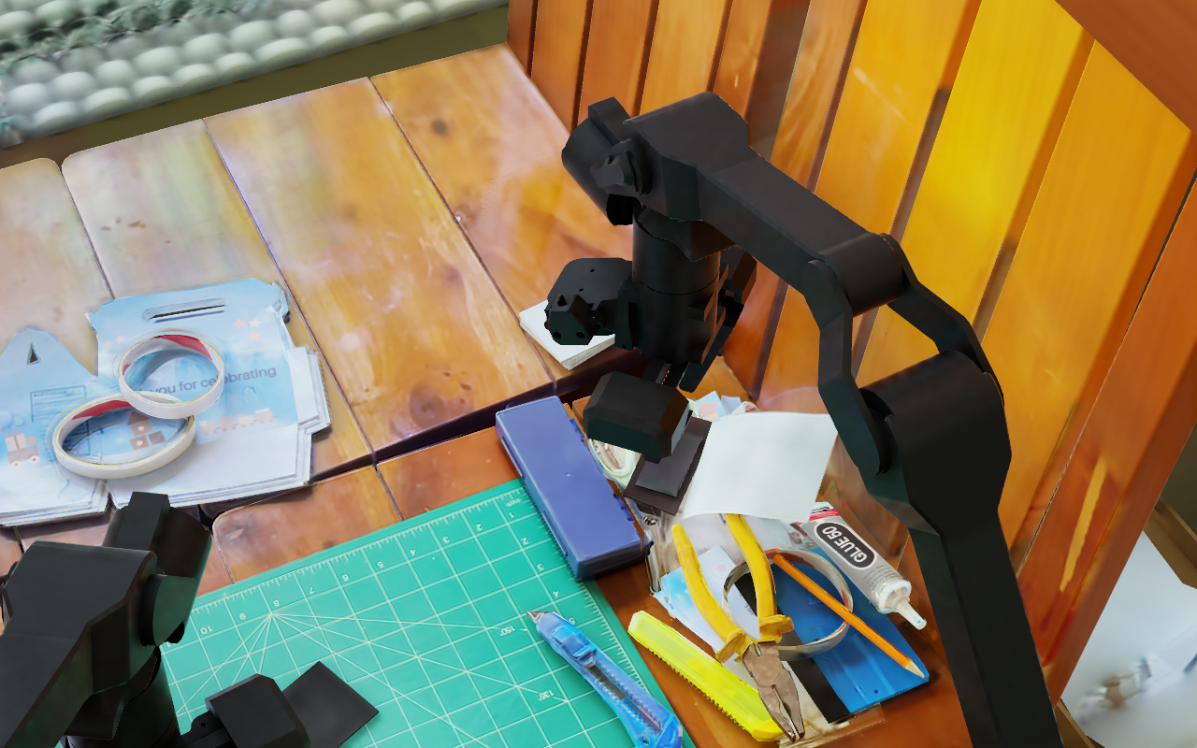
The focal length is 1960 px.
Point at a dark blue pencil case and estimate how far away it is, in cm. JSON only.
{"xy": [575, 477], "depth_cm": 140.4}
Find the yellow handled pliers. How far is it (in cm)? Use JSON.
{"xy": [775, 695], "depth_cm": 128.2}
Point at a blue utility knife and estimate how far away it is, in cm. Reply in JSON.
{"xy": [551, 625], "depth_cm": 132.8}
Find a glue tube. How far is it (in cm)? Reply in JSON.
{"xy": [844, 553], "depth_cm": 135.6}
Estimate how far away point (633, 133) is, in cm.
118.5
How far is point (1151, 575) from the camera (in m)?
1.53
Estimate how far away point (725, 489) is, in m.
1.38
